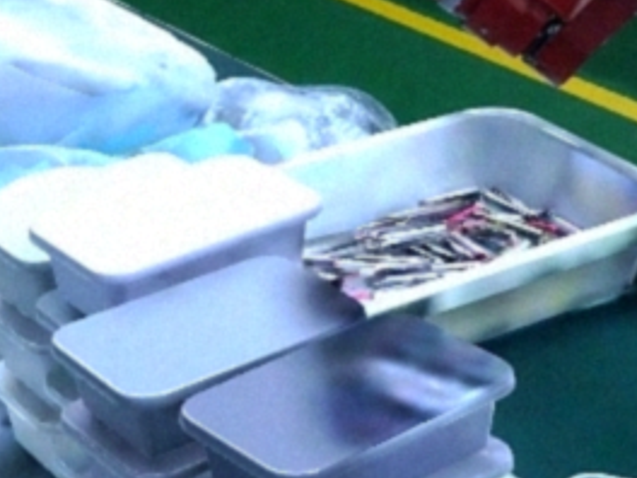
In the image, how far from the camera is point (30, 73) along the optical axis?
73.96 inches

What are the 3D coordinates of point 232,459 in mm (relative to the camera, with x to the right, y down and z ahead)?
(-47, 120, 1149)

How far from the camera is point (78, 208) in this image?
1.40 meters

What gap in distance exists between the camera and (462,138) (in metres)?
1.88

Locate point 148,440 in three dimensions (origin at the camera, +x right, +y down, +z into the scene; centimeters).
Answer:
(-9.9, 11.8, 123.0)

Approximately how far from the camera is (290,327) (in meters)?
1.27

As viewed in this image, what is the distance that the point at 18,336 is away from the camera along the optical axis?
4.781ft

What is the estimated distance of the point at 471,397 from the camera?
1.19 meters

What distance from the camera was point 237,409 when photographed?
118.6 cm

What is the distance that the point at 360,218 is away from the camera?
183.6 centimetres

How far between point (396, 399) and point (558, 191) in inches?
26.46

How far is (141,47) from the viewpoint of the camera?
1898 mm

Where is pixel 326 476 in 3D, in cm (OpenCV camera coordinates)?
(0.5, 12.7, 112.7)

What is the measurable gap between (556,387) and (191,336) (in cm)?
43.0
